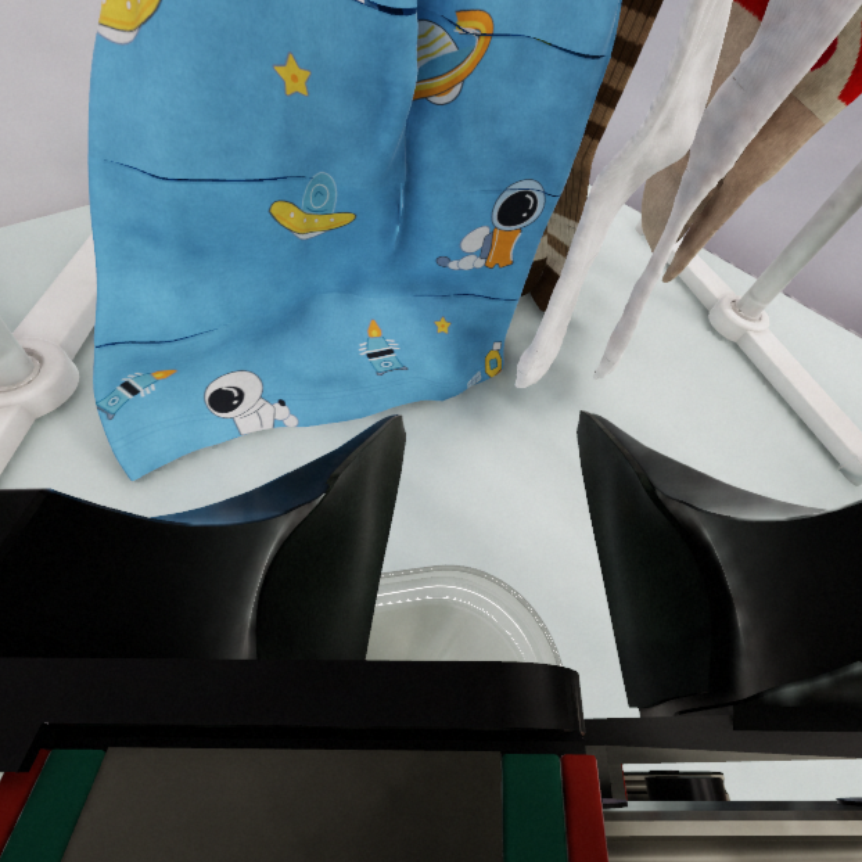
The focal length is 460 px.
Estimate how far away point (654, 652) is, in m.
0.086
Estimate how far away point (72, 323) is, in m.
0.304
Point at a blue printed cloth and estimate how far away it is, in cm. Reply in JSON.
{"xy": [397, 255], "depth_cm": 29.5}
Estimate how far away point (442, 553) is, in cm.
27.7
